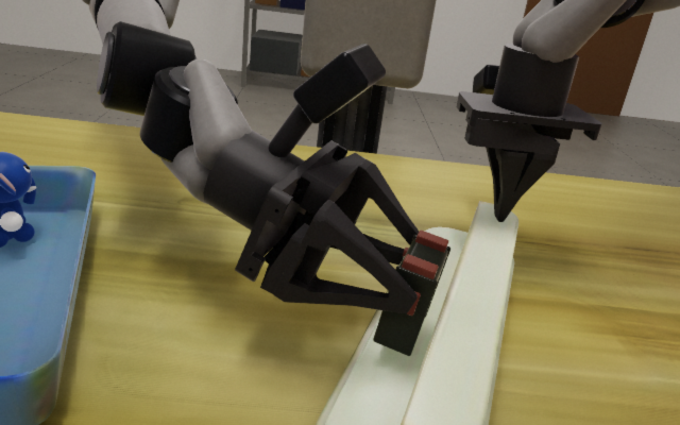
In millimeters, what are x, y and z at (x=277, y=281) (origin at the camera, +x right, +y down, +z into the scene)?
(-37, 40, 344)

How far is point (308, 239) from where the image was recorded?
12.75 inches

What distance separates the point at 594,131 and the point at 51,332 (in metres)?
0.41

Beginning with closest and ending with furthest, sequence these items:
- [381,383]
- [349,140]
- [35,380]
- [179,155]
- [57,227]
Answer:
[35,380] < [381,383] < [179,155] < [57,227] < [349,140]

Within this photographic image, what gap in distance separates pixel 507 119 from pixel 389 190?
12.1 cm

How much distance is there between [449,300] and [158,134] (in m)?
0.23

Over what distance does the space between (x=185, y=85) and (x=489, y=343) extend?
25.4 cm

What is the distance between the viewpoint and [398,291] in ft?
1.11

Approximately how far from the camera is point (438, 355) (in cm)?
33.2

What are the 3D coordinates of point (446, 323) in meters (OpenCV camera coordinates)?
(0.066, 0.069, 0.362)

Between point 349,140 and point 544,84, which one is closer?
point 544,84

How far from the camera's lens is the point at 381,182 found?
1.283 ft

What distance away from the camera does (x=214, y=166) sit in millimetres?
356

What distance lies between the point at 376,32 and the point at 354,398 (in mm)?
542

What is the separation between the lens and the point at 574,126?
1.465ft

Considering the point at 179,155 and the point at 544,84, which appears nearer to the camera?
the point at 179,155

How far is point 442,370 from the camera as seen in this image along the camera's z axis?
32.1cm

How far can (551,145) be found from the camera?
45.3cm

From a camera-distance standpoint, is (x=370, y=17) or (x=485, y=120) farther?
(x=370, y=17)

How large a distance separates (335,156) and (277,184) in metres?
0.09

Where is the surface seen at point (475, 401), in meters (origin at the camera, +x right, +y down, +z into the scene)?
(0.070, 0.098, 0.302)

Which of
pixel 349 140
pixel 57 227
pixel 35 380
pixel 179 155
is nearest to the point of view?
pixel 35 380

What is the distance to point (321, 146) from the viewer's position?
0.96 meters
